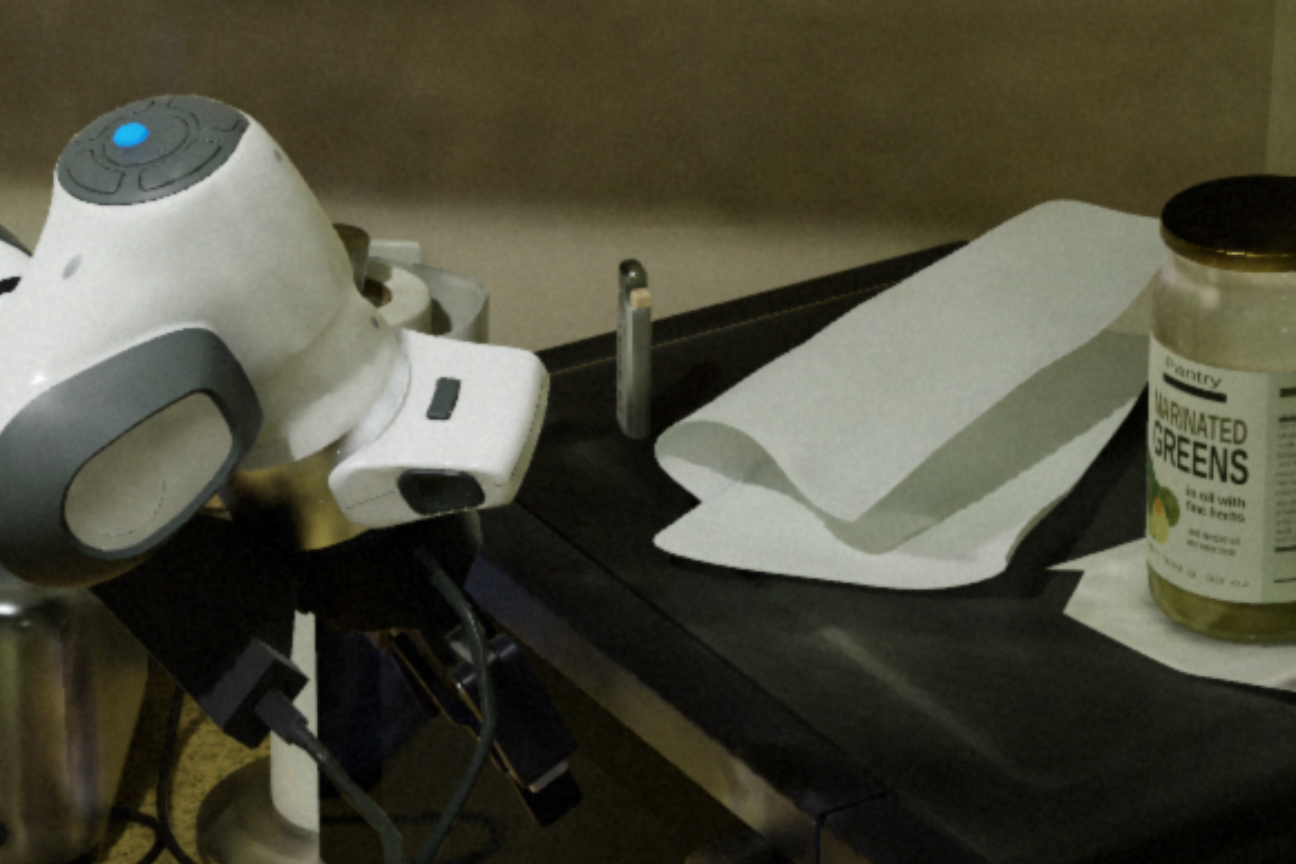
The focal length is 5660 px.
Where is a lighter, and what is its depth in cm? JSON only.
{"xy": [637, 324], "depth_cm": 254.0}
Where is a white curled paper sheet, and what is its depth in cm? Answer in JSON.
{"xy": [948, 369], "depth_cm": 252.2}
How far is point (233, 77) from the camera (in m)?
2.844
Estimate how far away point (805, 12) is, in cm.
278.3
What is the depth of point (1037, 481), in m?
2.524
